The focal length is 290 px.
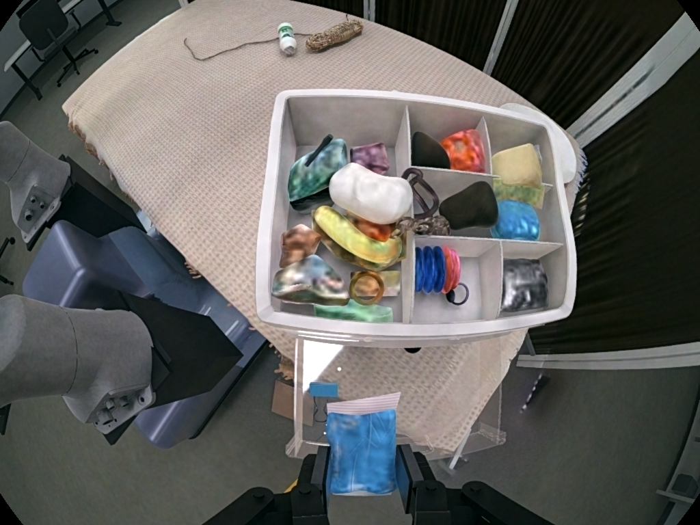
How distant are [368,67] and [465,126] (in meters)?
0.447

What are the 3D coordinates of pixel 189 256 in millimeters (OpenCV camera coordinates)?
(-240, -10, 388)

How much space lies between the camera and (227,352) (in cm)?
58.4

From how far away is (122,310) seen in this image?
350mm

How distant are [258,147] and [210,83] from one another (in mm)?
254

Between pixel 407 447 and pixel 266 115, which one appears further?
pixel 266 115

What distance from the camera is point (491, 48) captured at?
30.90 inches

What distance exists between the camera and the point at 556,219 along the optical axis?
0.564 ft

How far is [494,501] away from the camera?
0.074 m

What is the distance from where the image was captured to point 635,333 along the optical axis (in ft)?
1.531

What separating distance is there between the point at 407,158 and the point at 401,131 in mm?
33

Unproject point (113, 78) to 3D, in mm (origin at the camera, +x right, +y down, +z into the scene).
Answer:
(-713, -555, 533)

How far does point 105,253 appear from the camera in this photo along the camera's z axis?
0.478m

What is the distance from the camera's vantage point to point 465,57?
894 mm

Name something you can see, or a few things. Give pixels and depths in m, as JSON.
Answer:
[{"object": "blue packet", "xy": [369, 433], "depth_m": 0.130}, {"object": "camouflage rope", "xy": [339, 33], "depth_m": 0.502}]

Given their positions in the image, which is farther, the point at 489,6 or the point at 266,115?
the point at 489,6

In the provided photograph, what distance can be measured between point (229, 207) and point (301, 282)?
31.7cm

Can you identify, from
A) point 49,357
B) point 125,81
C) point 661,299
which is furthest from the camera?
point 125,81
